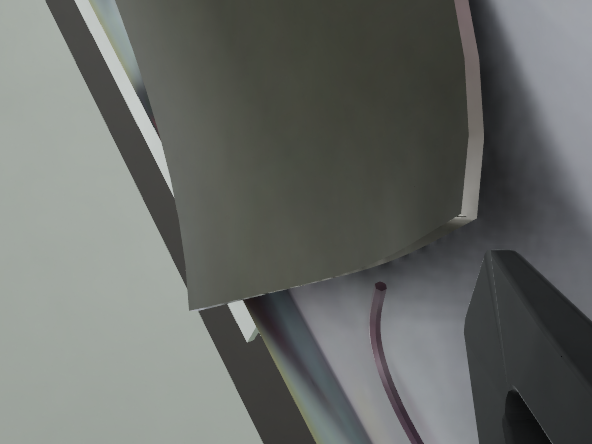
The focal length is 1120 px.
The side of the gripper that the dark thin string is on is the right.
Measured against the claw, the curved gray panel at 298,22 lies right.
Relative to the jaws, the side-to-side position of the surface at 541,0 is 2.2 inches to the right.
